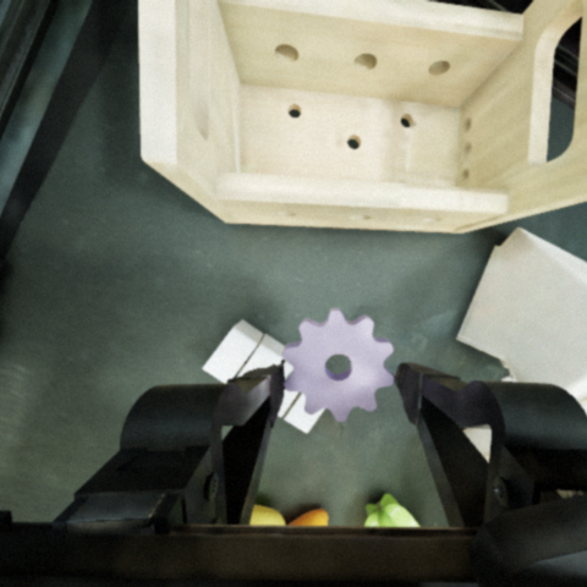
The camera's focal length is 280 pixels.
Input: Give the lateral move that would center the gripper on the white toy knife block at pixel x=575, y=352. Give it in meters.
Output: right 0.130 m
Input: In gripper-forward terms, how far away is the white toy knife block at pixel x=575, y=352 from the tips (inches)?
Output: about 0.5 in
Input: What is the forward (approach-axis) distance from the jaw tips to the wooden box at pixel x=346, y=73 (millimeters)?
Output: about 75 mm
